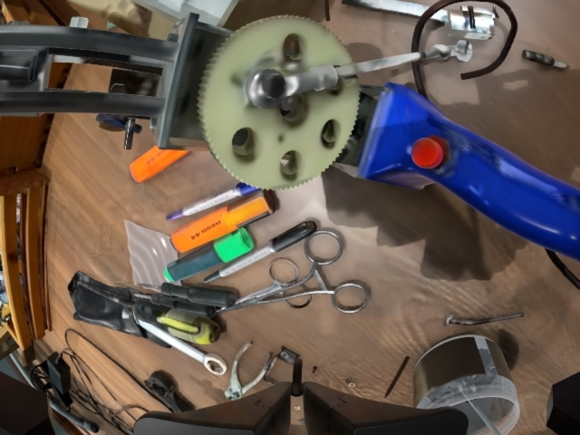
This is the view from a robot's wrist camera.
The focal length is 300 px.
pixel x=139, y=331 depth estimate - 361mm.
the wooden crate seen at x=33, y=223 depth value - 353mm.
depth of the steel pliers seen at x=233, y=388 - 333mm.
further back: the silver ring wrench seen at x=182, y=346 or the orange highlighter seen at x=246, y=214 - The silver ring wrench.
distance camera to the silver marker seen at x=243, y=262 - 270mm.
pixel x=416, y=205 camera range - 221mm.
